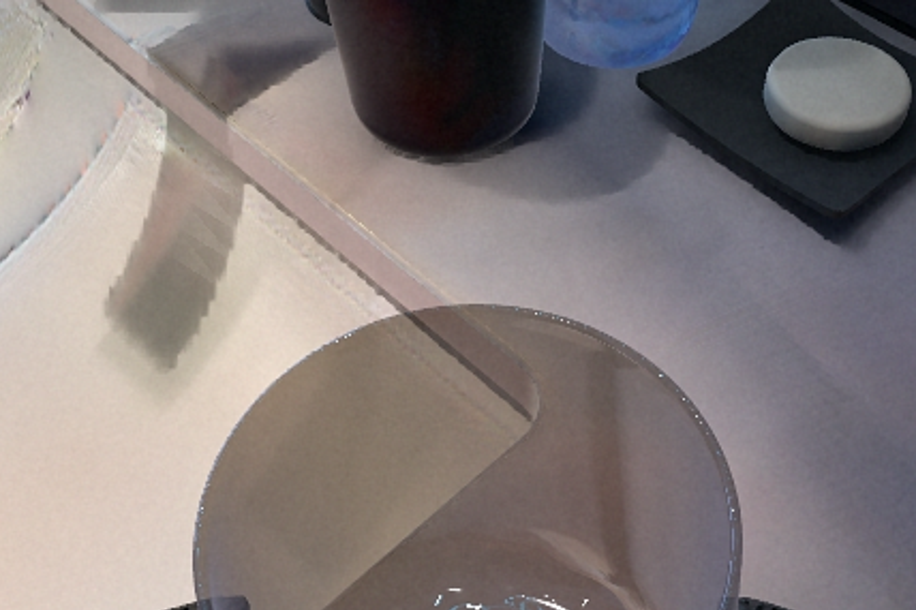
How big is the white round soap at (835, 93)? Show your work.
Physical size ≈ 4.4 cm
Opposite edges: (764, 93), (911, 93)
Apparent size = 911 - 764 = 147 px
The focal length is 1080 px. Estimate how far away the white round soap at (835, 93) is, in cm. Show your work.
Distance = focal length × physical size / apparent size = 1080 × 4.4 / 147 = 32.3 cm
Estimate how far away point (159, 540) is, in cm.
37.5
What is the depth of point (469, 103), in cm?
31.3
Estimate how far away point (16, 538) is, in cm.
38.6
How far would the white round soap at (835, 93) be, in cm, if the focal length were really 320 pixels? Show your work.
Distance = focal length × physical size / apparent size = 320 × 4.4 / 147 = 9.6 cm
